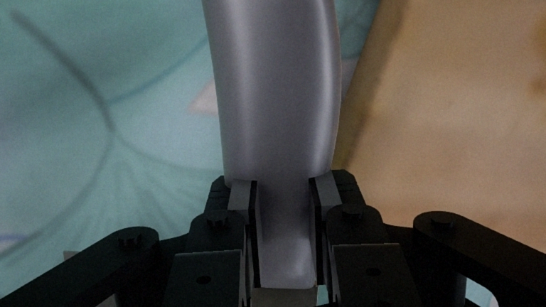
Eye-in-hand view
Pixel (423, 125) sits 8.4 inches from the camera.
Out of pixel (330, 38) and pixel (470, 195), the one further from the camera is pixel (470, 195).
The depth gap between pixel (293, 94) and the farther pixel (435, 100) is 3.2 inches.
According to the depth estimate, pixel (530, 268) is 3.7 inches from the camera.
